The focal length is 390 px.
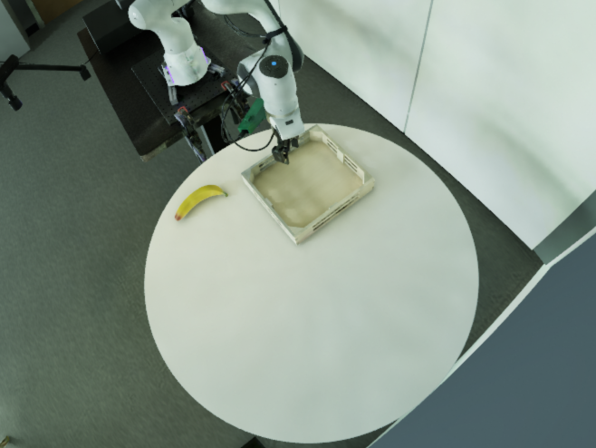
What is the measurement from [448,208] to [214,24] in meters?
1.28

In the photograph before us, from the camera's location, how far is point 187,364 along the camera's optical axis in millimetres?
997

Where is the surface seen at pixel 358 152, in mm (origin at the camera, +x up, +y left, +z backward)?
(233, -195, -1240)

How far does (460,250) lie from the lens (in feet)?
3.48

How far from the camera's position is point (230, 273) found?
1101 millimetres

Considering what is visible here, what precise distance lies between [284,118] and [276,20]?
0.826 feet

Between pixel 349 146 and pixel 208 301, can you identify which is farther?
pixel 349 146

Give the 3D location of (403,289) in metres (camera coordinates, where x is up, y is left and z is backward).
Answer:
(-0.183, -0.289, -1.031)

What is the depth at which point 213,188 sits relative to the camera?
1.19 metres

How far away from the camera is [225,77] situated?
1368 millimetres

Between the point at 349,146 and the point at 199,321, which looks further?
the point at 349,146

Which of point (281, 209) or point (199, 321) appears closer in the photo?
point (199, 321)

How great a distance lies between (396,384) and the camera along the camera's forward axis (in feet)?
3.02

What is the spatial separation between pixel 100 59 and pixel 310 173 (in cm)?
119.1

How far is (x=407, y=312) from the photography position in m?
1.00

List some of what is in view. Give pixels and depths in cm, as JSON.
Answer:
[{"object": "wooden crate", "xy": [324, 188], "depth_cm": 118.8}]

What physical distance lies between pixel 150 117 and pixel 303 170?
24.34 inches

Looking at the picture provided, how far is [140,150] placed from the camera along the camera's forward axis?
1.27 metres
